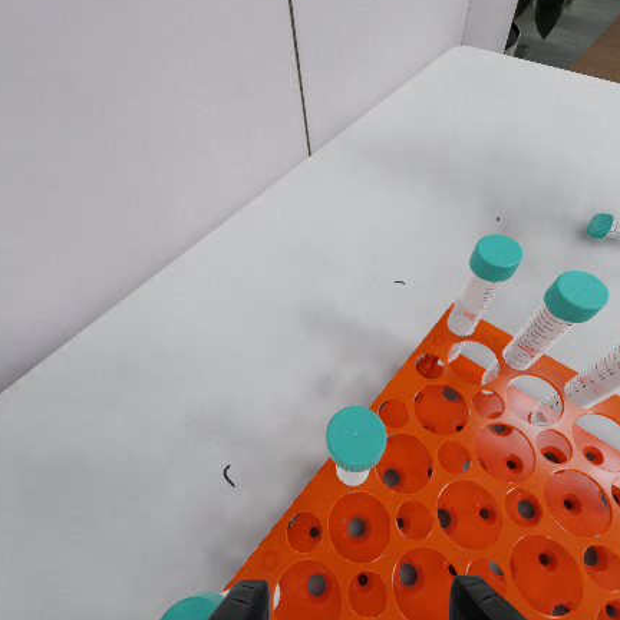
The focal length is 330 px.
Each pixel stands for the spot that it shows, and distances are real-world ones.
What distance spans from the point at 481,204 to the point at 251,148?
0.791 feet

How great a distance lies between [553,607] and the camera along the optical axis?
0.480ft

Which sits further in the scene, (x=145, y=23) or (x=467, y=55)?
(x=467, y=55)

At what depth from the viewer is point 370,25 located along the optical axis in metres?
0.420

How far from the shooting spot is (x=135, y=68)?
10.53 inches

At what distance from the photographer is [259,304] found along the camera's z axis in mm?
299

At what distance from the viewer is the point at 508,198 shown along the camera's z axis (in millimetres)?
349

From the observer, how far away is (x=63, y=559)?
197 mm

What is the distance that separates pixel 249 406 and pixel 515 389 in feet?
0.629

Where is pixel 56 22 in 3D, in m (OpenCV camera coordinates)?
(-0.142, -0.159, 0.230)

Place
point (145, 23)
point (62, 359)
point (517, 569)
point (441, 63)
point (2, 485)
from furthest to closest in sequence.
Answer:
point (441, 63), point (62, 359), point (145, 23), point (2, 485), point (517, 569)

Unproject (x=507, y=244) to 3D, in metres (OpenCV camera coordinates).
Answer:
(0.094, -0.026, 0.153)

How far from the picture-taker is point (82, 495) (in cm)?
21.8

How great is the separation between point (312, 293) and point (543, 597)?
25.2 centimetres

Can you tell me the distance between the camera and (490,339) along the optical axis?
0.628 feet

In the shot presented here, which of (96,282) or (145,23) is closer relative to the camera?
(145,23)

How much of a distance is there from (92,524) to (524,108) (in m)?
0.620

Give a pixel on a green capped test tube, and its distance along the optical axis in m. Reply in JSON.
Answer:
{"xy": [581, 391], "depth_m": 0.155}
